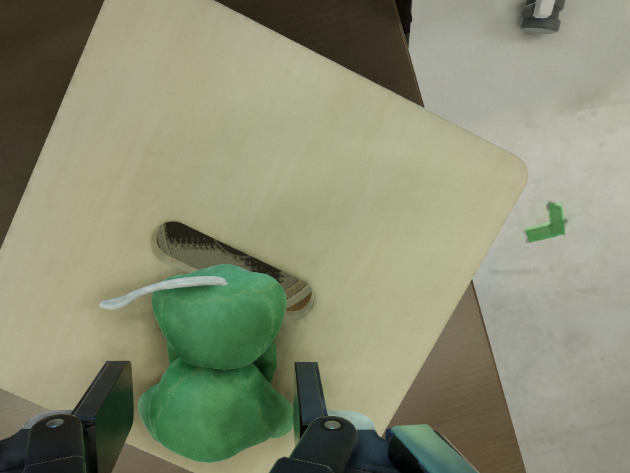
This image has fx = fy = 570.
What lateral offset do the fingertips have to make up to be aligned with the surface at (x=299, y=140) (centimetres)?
2.8 centimeters to the right

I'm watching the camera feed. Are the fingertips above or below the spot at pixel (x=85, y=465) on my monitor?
above

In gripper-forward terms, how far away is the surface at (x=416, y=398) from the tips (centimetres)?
12.7 centimeters

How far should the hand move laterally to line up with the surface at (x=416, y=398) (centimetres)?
10.1 centimeters to the right

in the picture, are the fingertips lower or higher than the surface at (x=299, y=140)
lower

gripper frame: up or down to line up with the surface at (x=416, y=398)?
down

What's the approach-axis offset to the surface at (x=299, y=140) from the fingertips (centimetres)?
1.2 centimeters

